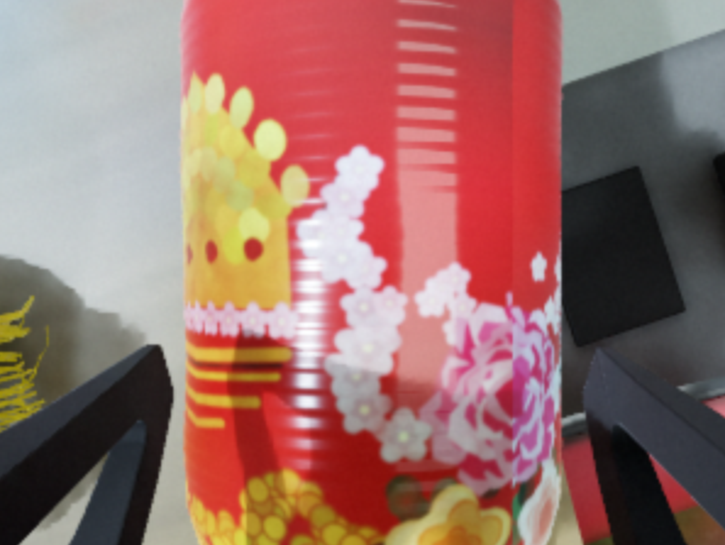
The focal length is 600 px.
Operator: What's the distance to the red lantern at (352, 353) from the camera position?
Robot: 12.6 cm
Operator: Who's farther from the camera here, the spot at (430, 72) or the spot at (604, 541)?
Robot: The spot at (604, 541)
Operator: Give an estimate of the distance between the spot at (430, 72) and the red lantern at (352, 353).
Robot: 6.1 cm
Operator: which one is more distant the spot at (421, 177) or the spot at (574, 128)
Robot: The spot at (574, 128)
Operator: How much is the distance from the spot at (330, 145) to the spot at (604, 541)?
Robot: 55.4 cm
